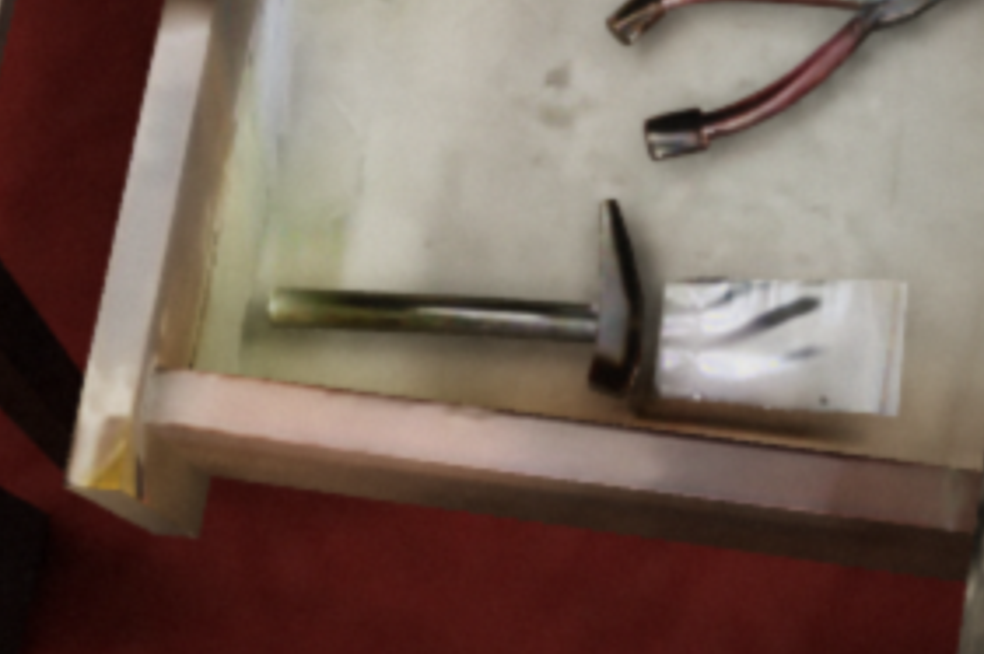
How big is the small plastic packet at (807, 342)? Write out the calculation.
Actual size ≈ 7.7 cm
Endpoints: (659, 334), (903, 348)
Size in pixels = √((903 − 659)² + (348 − 334)²) = 244 px
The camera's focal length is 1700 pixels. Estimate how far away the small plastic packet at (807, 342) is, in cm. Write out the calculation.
Depth = focal length × actual size ÷ size in pixels = 1700 × 7.7 ÷ 244 = 53.6 cm
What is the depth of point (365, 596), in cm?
124.9
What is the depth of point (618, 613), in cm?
124.2
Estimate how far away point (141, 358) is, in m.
0.47
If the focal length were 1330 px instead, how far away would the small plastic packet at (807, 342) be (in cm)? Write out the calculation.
Depth = focal length × actual size ÷ size in pixels = 1330 × 7.7 ÷ 244 = 42.0 cm
